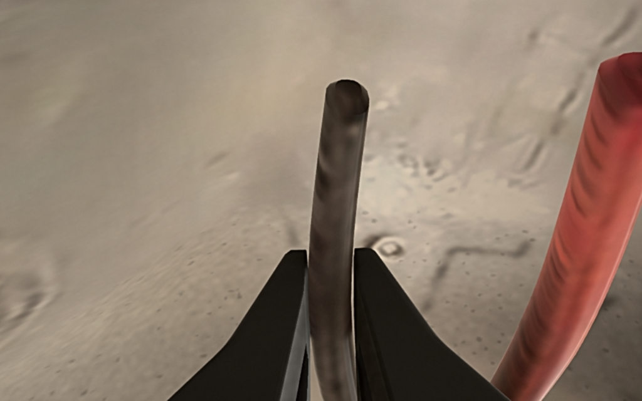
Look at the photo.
the surface at <567, 293> distance from lens	4 in
which farther the surface at <464, 363> vs the surface at <380, 156>	the surface at <380, 156>
est. distance the surface at <464, 363> to the surface at <380, 156>	4 in
the surface at <547, 362> depth (from camera)	5 in
3D distance between the surface at <118, 319> and the surface at <289, 114>	3 in
measured distance the surface at <567, 293> to the surface at <176, 93>	3 in
the surface at <176, 93> vs the surface at <289, 114> closest	the surface at <176, 93>
